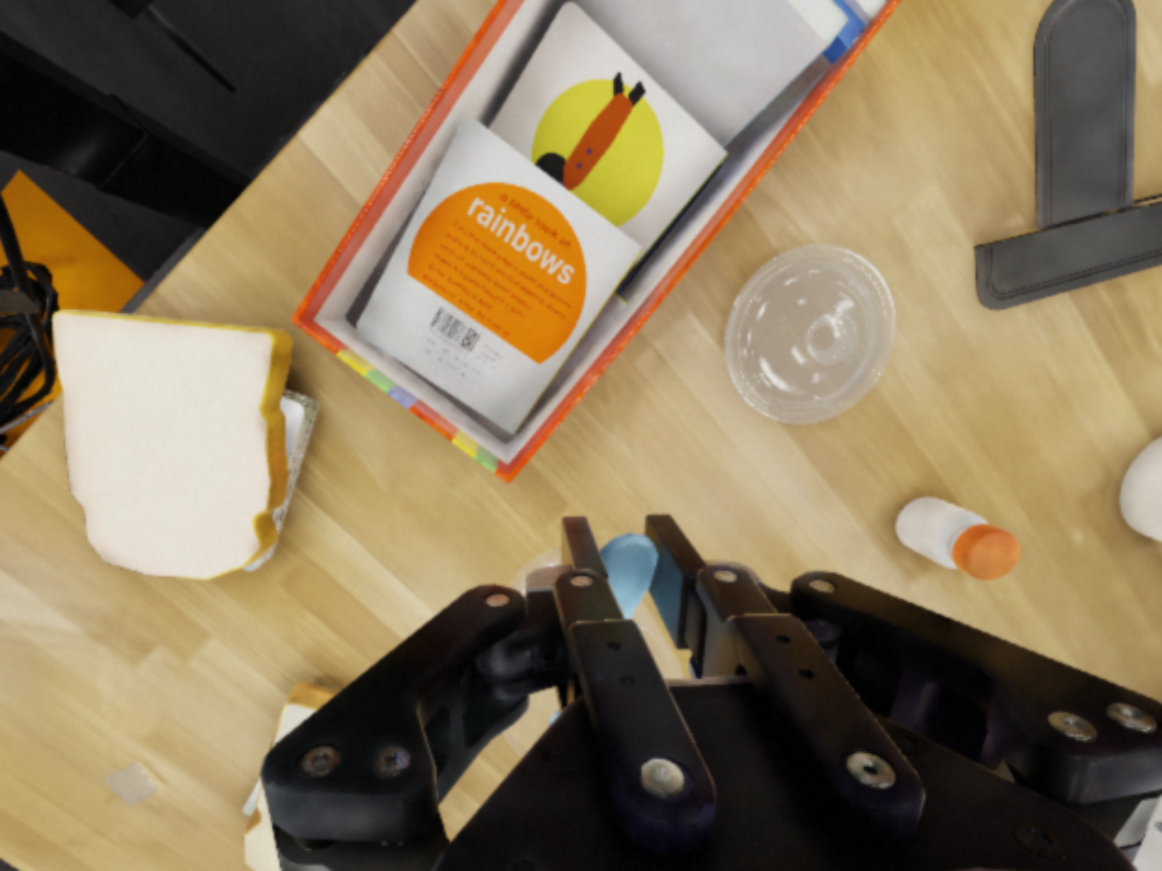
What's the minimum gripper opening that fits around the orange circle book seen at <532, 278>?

8.7 cm.

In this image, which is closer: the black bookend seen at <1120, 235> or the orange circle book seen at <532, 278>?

The orange circle book.

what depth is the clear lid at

30.7 cm.

